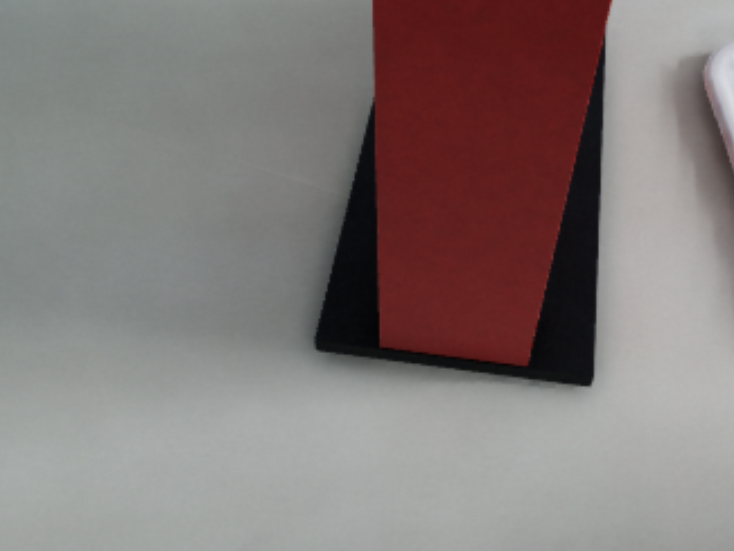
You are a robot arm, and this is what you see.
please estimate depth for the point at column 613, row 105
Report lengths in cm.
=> It's about 45.2 cm away.
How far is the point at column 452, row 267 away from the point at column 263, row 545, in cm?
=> About 11.8 cm.
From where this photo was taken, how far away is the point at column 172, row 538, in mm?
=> About 330 mm.
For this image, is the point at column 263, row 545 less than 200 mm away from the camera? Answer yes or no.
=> No
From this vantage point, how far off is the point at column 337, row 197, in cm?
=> The point at column 337, row 197 sits about 42.0 cm away.
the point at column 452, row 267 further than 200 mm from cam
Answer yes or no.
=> Yes
